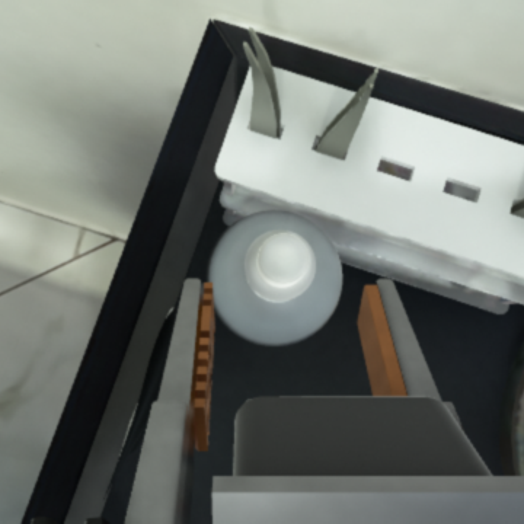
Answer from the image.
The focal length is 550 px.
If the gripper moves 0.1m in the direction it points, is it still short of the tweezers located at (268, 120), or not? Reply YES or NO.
NO
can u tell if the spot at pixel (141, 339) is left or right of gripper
left
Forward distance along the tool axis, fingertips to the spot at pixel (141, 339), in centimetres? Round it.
approximately 3cm
